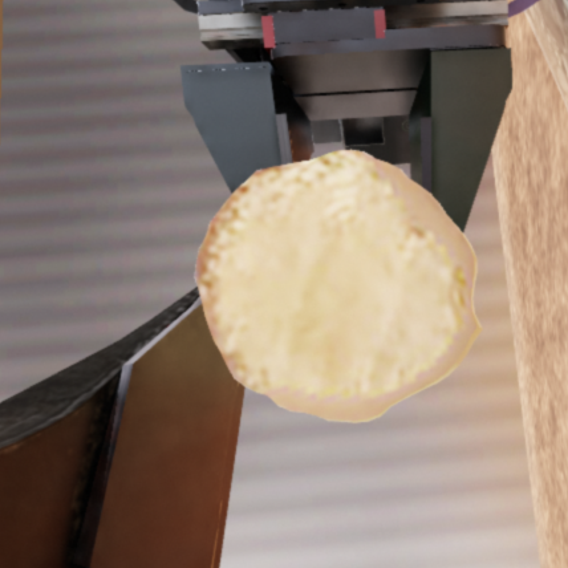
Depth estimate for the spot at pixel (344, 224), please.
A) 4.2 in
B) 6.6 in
A
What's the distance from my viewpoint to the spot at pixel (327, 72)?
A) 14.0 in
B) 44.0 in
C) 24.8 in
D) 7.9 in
D
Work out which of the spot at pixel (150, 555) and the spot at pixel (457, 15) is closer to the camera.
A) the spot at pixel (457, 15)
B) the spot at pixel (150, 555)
B
